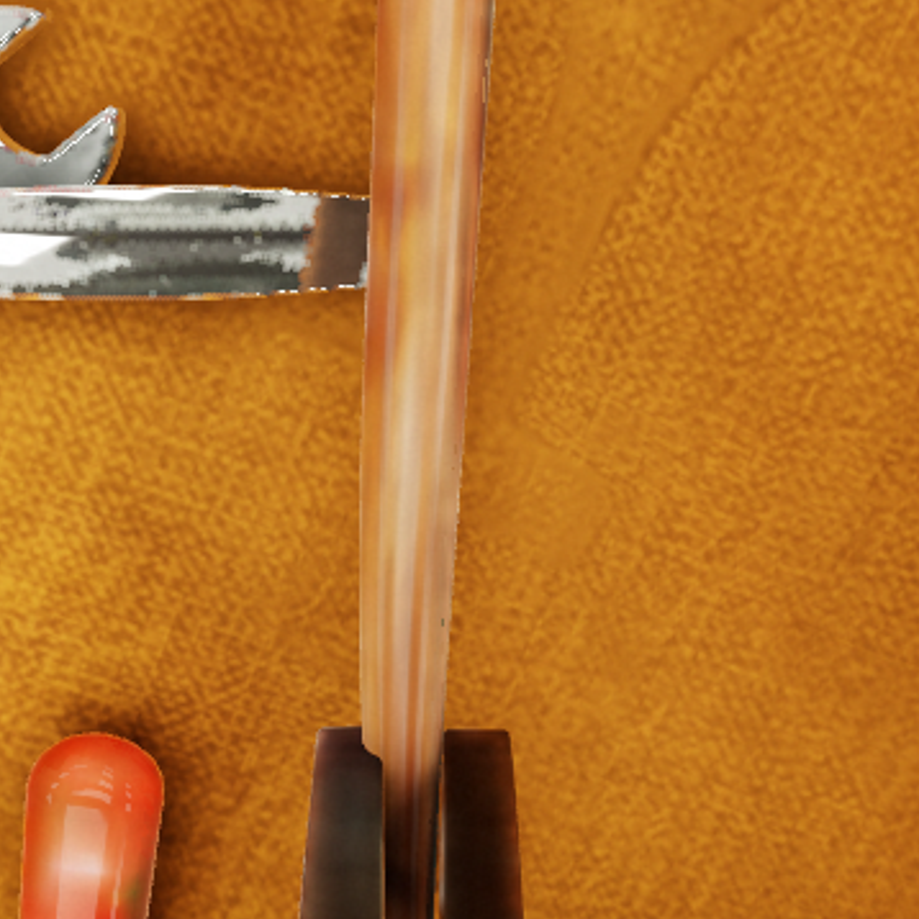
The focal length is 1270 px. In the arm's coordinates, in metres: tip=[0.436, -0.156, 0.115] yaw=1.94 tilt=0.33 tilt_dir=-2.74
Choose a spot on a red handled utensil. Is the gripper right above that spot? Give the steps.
Red handled utensil: at (83, 820)
Spot straight below the gripper: (410, 695)
Offset right in the picture ≈ -0.043 m
Offset up in the picture ≈ -0.013 m
Picture right, in the arm's axes = (cos(yaw), sin(yaw)) = (cos(1.94), sin(1.94)) = (-0.361, 0.933)
Picture up, in the arm's axes = (-sin(yaw), cos(yaw)) = (-0.933, -0.361)
Move = offset right × picture right + offset up × picture up = -0.043 × (-0.361, 0.933) + (-0.013) × (-0.933, -0.361) = (0.028, -0.035) m
Target = tip + move = (0.436, -0.156) + (0.028, -0.035) = (0.464, -0.191) m
Length of the move = √(0.028² + (-0.035)²) = 0.045 m
Lined up (within 0.02 m)? 0.045 ≥ 0.02, so no
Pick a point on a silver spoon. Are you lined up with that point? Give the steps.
Silver spoon: at (157, 232)
Spot straight below the gripper: (410, 695)
Offset right in the picture ≈ -0.032 m
Offset up in the picture ≈ 0.063 m
Picture right, in the arm's axes = (cos(yaw), sin(yaw)) = (cos(1.94), sin(1.94)) = (-0.361, 0.933)
Picture up, in the arm's axes = (-sin(yaw), cos(yaw)) = (-0.933, -0.361)
Move = offset right × picture right + offset up × picture up = -0.032 × (-0.361, 0.933) + 0.063 × (-0.933, -0.361) = (-0.047, -0.053) m
Target = tip + move = (0.436, -0.156) + (-0.047, -0.053) = (0.389, -0.209) m
Length of the move = √((-0.047)² + (-0.053)²) = 0.071 m
Lined up (within 0.02 m)? 0.071 ≥ 0.02, so no
